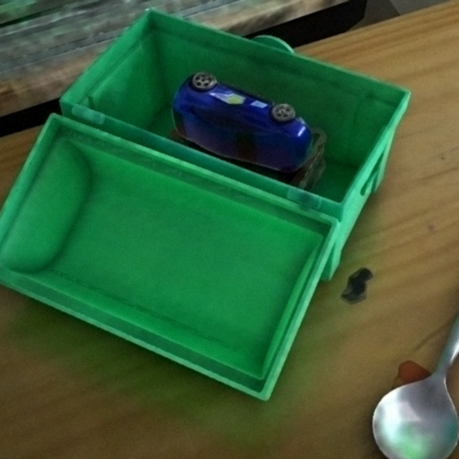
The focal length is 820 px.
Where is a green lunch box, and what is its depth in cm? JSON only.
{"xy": [205, 279], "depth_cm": 37.2}
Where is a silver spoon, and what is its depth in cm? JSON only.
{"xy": [429, 414], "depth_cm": 34.5}
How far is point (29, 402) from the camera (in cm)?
34.2
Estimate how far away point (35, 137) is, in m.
0.434
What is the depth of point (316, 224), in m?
0.342
